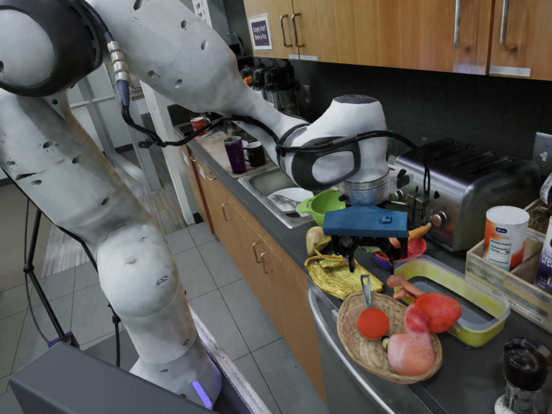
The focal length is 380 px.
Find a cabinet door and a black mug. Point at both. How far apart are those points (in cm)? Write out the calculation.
Cabinet door: pixel (248, 240), depth: about 178.5 cm
Black mug: pixel (255, 150), depth: about 175.1 cm
Difference in the image plane: about 42.0 cm
Depth difference = 178.5 - 175.1 = 3.4 cm
Total distance = sqrt(difference in the image plane^2 + depth difference^2) = sqrt(42.0^2 + 3.4^2) = 42.1 cm
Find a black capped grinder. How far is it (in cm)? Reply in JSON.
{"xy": [526, 368], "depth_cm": 52.4}
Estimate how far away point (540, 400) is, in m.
0.628
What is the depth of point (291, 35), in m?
1.334
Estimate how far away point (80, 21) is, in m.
0.389
